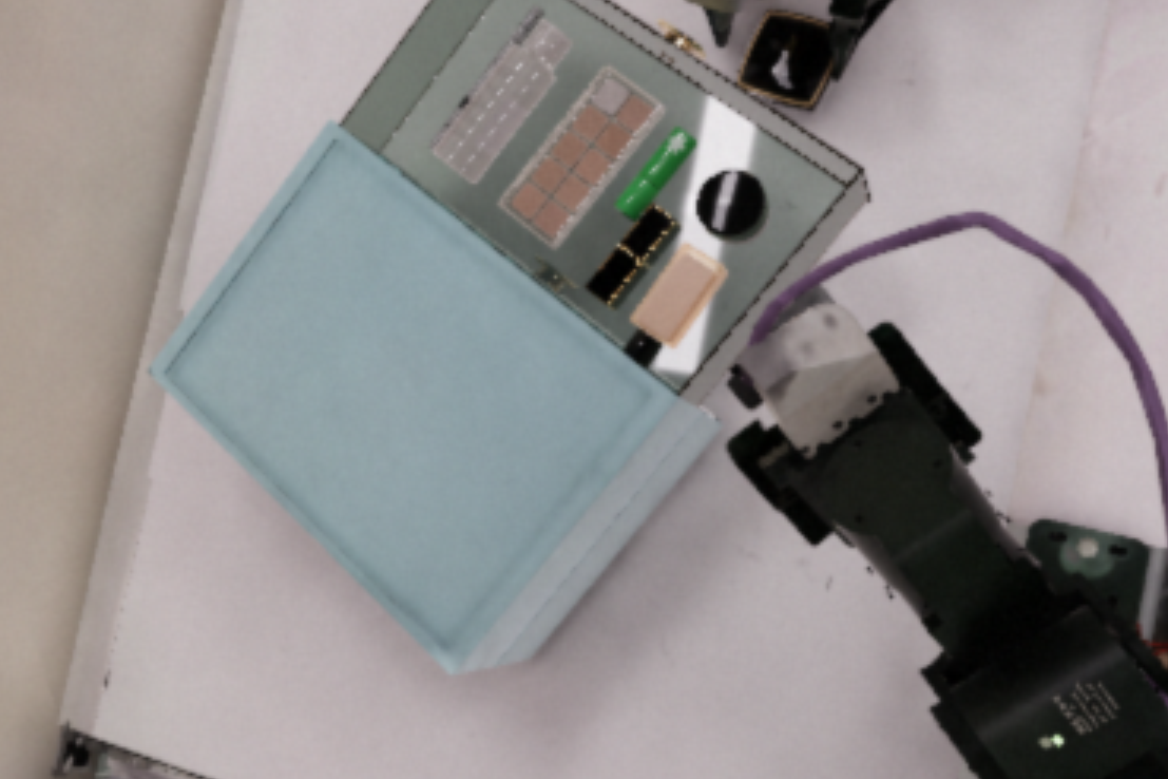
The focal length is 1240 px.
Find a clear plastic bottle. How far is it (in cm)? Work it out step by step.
Pixel: (495, 125)
Edge pixels: (453, 167), (540, 53)
Size in pixels = sqrt((540 - 453)**2 + (167 - 53)**2) = 143 px
Real size ~ 10.0 cm
Depth = focal length * real size / size in pixels = 1240 * 10.0 / 143 = 86.7 cm
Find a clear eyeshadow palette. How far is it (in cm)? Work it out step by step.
Pixel: (599, 140)
Edge pixels: (525, 225), (637, 85)
Size in pixels = sqrt((637 - 525)**2 + (225 - 85)**2) = 179 px
Real size ~ 12.5 cm
Depth = focal length * real size / size in pixels = 1240 * 12.5 / 179 = 86.6 cm
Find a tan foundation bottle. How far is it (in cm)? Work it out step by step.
Pixel: (666, 308)
Edge pixels: (651, 335), (706, 256)
Size in pixels = sqrt((706 - 651)**2 + (335 - 256)**2) = 96 px
Real size ~ 6.3 cm
Depth = focal length * real size / size in pixels = 1240 * 6.3 / 96 = 81.4 cm
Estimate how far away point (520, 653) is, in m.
0.915
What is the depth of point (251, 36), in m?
1.125
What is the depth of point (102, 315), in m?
1.079
